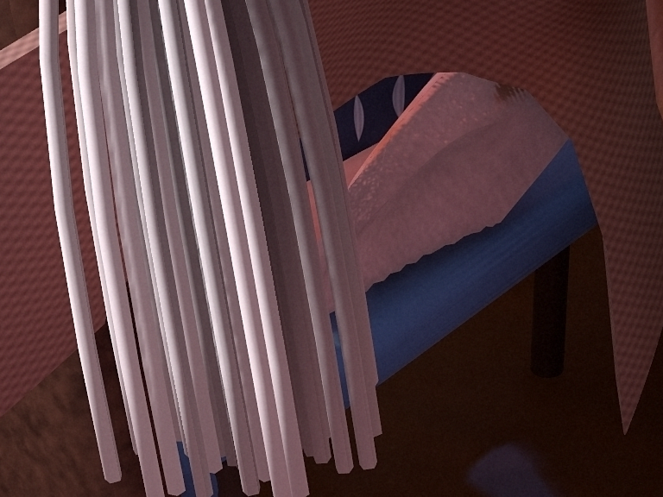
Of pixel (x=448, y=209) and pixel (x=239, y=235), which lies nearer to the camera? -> Looking at pixel (x=448, y=209) and pixel (x=239, y=235), the camera sits closer to pixel (x=239, y=235).
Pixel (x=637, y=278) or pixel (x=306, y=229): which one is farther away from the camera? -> Between pixel (x=637, y=278) and pixel (x=306, y=229), the greater distance from the camera belongs to pixel (x=637, y=278).
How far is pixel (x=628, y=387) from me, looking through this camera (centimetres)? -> Pixel (x=628, y=387) lies at roughly 97.6 centimeters from the camera.
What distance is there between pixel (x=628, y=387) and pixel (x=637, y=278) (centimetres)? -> In the real scene, pixel (x=628, y=387) and pixel (x=637, y=278) are separated by 5.7 centimeters, point to point.
